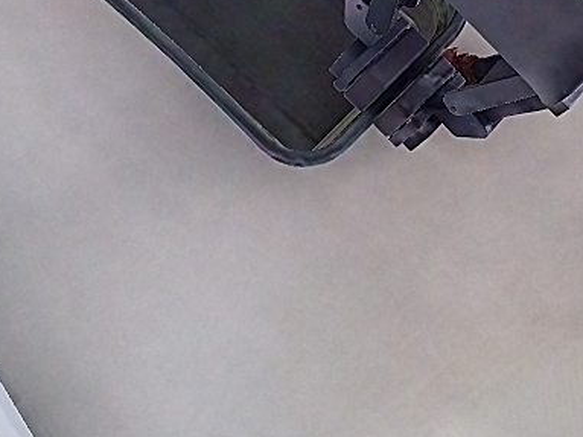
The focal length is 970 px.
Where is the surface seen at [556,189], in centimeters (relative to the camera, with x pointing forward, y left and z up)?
(49.5, -13.7, 1.5)

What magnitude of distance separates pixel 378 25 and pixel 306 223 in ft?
0.497

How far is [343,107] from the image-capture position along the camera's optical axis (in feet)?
1.442

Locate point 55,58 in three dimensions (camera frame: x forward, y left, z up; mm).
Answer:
(497, 118, 80)

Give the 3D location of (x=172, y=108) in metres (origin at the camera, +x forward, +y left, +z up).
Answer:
(0.495, 0.059, 0.055)

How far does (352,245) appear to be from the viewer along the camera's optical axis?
0.484m

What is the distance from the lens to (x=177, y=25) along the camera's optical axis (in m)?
0.445

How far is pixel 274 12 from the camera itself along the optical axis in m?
0.448

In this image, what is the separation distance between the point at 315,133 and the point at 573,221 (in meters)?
0.150

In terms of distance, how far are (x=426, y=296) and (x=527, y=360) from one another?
0.059 m

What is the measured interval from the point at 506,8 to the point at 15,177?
10.69 inches

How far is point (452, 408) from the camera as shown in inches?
18.48

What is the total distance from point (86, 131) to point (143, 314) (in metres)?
0.096

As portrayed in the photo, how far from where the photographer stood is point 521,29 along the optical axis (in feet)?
1.018

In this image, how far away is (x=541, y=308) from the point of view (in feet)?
1.581

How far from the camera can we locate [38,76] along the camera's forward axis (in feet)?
1.623

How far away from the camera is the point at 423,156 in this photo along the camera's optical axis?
496 millimetres

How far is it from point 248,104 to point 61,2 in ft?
0.428
